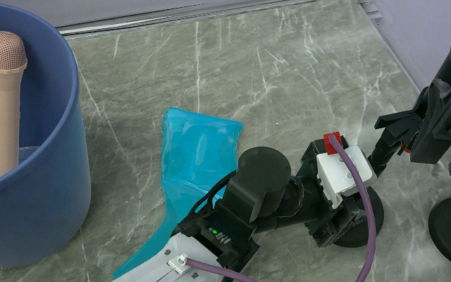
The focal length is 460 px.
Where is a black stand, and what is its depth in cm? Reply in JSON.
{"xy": [377, 160], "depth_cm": 54.7}
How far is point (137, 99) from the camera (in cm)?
77.6
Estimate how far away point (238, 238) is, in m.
0.518
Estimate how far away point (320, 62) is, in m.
0.847
